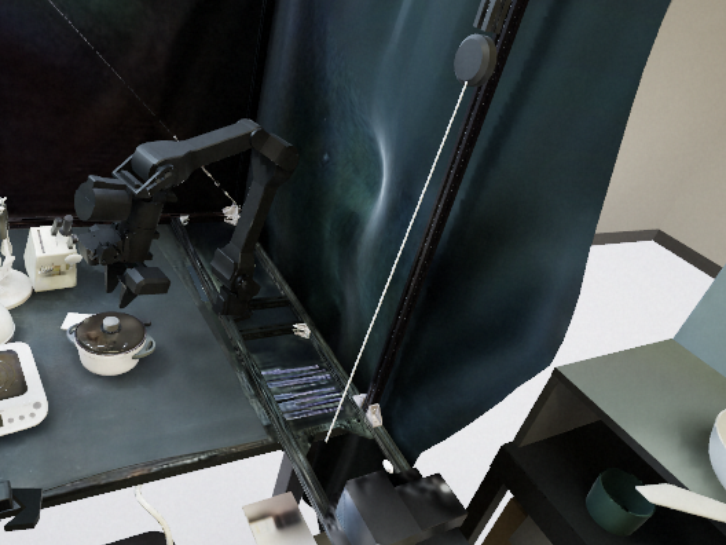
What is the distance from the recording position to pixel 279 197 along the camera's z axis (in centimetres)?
135.4

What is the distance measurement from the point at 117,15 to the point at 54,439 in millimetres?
847

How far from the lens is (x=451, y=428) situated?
0.969 metres

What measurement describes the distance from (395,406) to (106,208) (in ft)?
1.955

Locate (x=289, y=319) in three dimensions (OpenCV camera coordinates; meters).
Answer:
(-0.165, 0.106, 1.258)

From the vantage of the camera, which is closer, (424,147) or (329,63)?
(424,147)

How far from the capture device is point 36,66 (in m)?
1.128

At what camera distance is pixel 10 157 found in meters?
1.199

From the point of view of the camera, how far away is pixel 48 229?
108.1cm

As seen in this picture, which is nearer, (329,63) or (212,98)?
(329,63)

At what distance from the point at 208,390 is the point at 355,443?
35.6cm

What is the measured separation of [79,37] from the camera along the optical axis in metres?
1.138

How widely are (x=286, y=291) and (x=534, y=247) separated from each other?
2.183 ft

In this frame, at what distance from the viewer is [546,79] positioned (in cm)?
71.7

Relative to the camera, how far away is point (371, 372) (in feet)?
3.694

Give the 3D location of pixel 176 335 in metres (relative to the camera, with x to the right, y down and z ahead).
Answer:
(-0.375, 0.126, 1.119)

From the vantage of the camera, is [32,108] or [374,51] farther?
[32,108]
